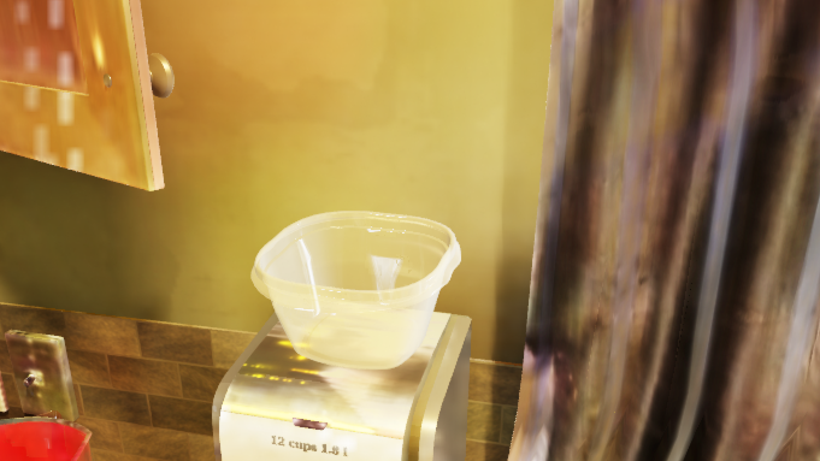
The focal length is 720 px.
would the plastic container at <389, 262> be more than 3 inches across Yep.
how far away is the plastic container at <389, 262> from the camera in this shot From the lens, the plastic container at <389, 262> is about 26.6 inches away.
